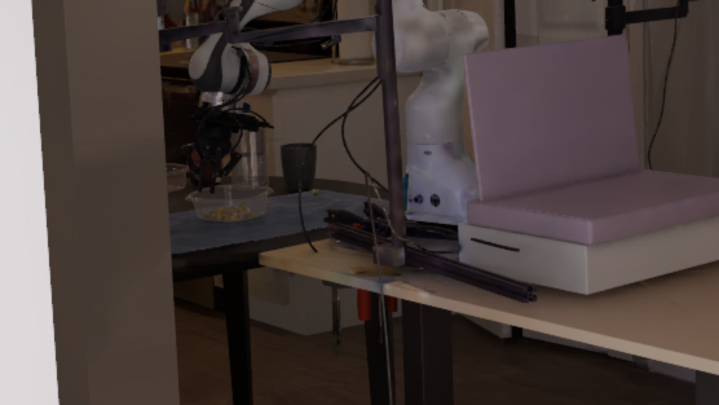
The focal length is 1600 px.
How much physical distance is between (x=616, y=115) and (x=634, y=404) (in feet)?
6.20

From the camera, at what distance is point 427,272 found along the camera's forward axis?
2.79 meters

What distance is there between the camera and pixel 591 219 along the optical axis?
2501 millimetres

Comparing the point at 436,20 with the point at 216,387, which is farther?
the point at 216,387

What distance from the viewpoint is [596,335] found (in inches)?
92.45

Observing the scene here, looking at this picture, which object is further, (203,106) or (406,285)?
(203,106)

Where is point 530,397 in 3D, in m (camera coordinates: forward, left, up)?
(4.704, -0.504, -0.574)

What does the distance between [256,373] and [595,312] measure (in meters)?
2.70

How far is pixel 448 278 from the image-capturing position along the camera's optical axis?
2.74 meters

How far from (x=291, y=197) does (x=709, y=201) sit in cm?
132.4

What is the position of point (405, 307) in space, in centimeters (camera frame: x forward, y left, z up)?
(316.2, -9.1, -20.7)

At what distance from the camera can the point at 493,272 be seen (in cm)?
268.7

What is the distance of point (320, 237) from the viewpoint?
10.825 feet

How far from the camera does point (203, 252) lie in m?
3.19

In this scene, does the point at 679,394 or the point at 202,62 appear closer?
the point at 202,62

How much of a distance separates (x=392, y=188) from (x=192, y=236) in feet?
2.25

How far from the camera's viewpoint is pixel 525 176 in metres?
2.76
